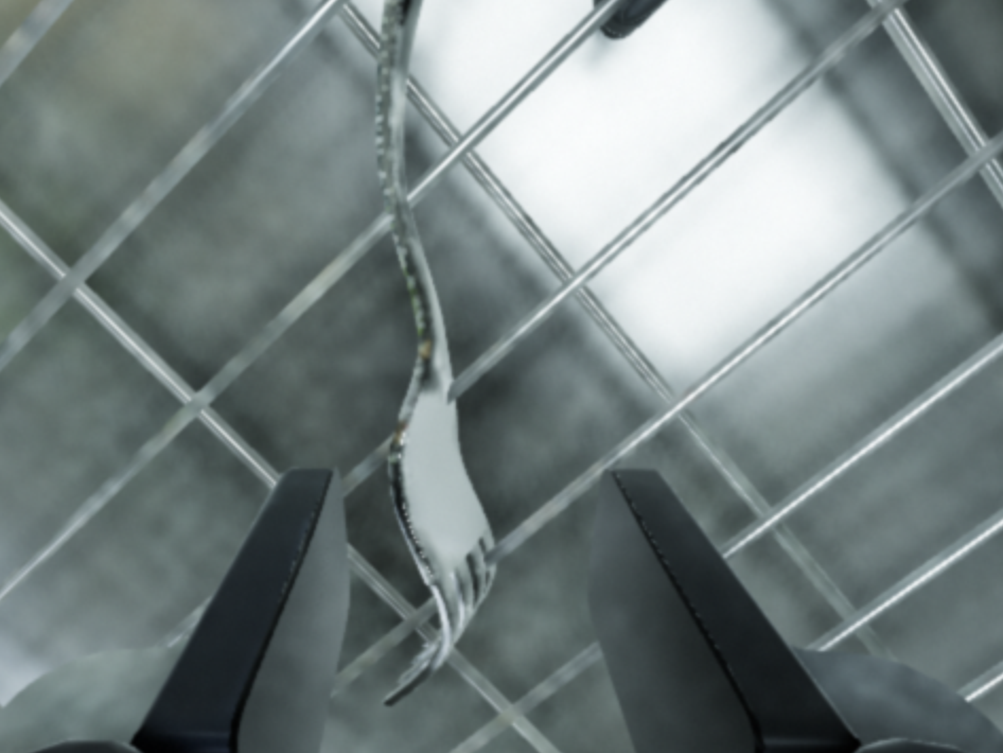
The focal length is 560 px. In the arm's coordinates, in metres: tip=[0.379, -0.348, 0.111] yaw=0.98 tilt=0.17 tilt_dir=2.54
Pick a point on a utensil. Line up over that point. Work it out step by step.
Utensil: at (437, 478)
Going straight down, the gripper lands at: (460, 438)
Offset right in the picture ≈ -0.004 m
Offset up in the picture ≈ 0.001 m
Picture right, in the arm's axes = (cos(yaw), sin(yaw)) = (cos(0.98), sin(0.98)) = (0.557, 0.830)
Picture up, in the arm's axes = (-sin(yaw), cos(yaw)) = (-0.830, 0.557)
Move = offset right × picture right + offset up × picture up = -0.004 × (0.557, 0.830) + 0.001 × (-0.830, 0.557) = (-0.003, -0.003) m
Goal = tip + move = (0.379, -0.348) + (-0.003, -0.003) = (0.376, -0.351) m
Length of the move = √((-0.003)² + (-0.003)²) = 0.004 m
Lined up already (within 0.02 m)? 0.004 < 0.02, so yes
